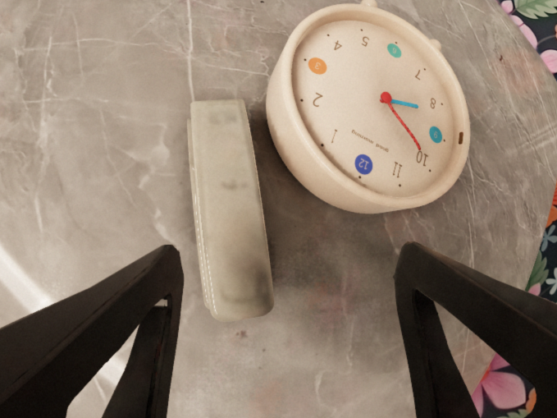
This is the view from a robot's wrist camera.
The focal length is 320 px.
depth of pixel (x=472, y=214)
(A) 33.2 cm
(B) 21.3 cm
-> B
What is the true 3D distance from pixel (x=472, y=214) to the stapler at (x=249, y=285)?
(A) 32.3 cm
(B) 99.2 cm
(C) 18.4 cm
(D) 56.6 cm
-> C
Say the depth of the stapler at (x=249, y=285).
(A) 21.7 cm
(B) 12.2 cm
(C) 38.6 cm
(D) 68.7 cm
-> B
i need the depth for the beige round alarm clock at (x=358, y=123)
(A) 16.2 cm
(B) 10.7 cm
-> A
